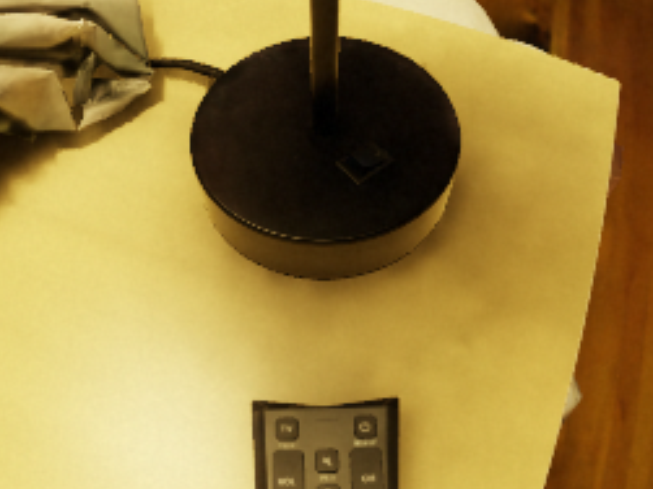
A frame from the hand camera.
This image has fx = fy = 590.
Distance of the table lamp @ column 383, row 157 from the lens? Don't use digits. twenty-four centimetres
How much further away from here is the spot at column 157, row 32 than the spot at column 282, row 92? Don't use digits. seven centimetres
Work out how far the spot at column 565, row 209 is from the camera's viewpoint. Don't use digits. twenty-seven centimetres
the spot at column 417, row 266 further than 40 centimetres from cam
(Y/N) N
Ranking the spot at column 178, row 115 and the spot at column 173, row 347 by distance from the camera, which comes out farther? the spot at column 178, row 115
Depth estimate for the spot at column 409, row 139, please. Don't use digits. twenty-five centimetres
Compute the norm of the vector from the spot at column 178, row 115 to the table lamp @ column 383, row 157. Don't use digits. twelve centimetres
